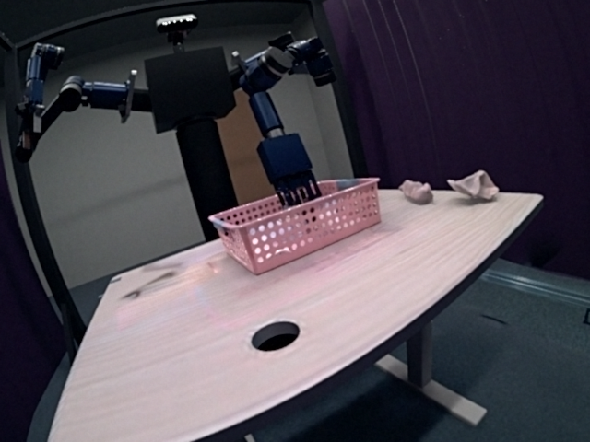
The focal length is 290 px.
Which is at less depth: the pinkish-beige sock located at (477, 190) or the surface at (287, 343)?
The pinkish-beige sock located at (477, 190) is nearer the lens.
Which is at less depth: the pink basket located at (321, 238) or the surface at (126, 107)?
The pink basket located at (321, 238) is nearer the lens.
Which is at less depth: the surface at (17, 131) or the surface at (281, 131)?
The surface at (281, 131) is nearer the lens.
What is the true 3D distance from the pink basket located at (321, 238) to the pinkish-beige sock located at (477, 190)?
Around 321 millimeters, point to point.
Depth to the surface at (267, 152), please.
Maybe 519 millimeters.
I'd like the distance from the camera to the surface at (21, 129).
Somewhere near 502 millimeters.
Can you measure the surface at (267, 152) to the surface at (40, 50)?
Around 810 millimeters, point to point.
